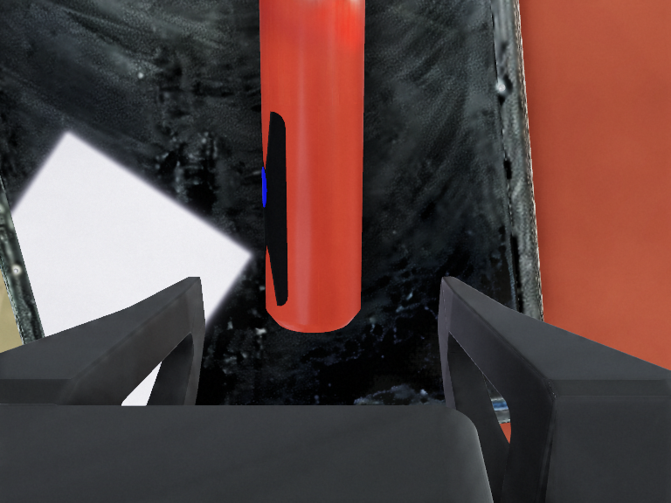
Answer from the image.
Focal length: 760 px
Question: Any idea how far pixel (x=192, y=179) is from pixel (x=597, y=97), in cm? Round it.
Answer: 13 centimetres

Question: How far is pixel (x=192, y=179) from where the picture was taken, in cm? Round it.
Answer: 24 centimetres

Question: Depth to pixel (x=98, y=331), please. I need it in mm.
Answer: 121 millimetres

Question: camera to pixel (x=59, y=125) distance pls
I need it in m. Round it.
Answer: 0.23 metres

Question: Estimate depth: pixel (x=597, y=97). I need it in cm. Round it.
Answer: 24 centimetres

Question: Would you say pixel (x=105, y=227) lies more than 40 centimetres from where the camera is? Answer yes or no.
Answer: no

